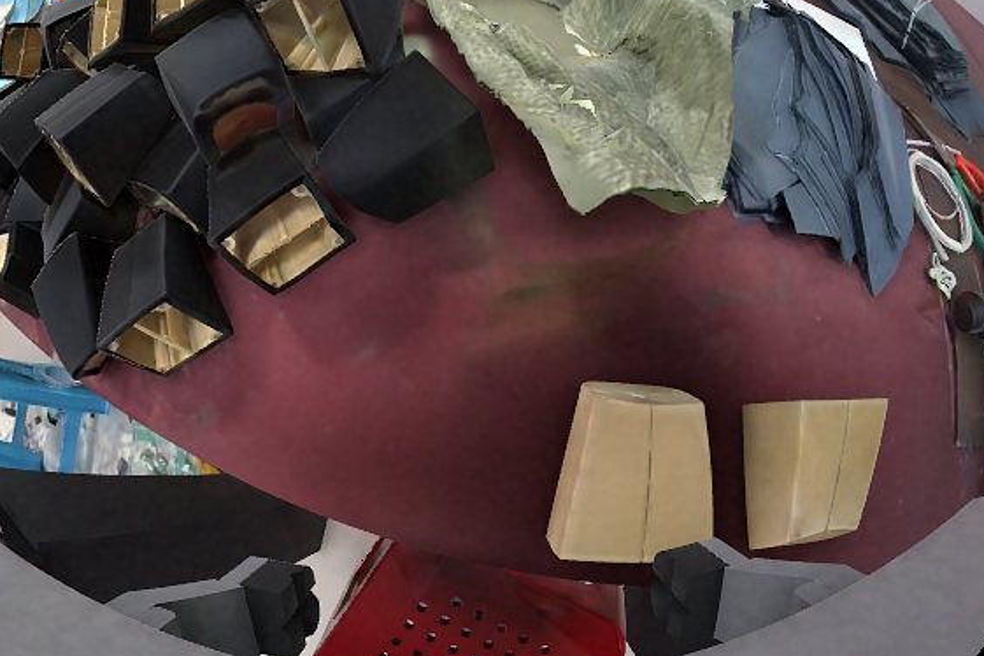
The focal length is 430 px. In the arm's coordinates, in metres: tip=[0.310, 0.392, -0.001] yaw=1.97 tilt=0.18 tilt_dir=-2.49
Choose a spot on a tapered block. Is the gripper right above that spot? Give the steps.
Tapered block: at (637, 449)
Where the gripper would land: (494, 518)
Error right in the picture ≈ 0.053 m
Error up in the picture ≈ 0.028 m
Picture right, in the arm's axes = (cos(yaw), sin(yaw)) = (cos(1.97), sin(1.97)) = (-0.389, 0.921)
Picture up, in the arm's axes = (-sin(yaw), cos(yaw)) = (-0.921, -0.389)
Move = error right * picture right + error up * picture up = 0.053 * (-0.389, 0.921) + 0.028 * (-0.921, -0.389) = (-0.046, 0.038) m
Goal = tip + move = (0.310, 0.392) + (-0.046, 0.038) = (0.264, 0.430) m
Length of the move = sqrt((-0.046)^2 + 0.038^2) = 0.060 m
Lined up (within 0.02 m)? 0.060 >= 0.02, so no
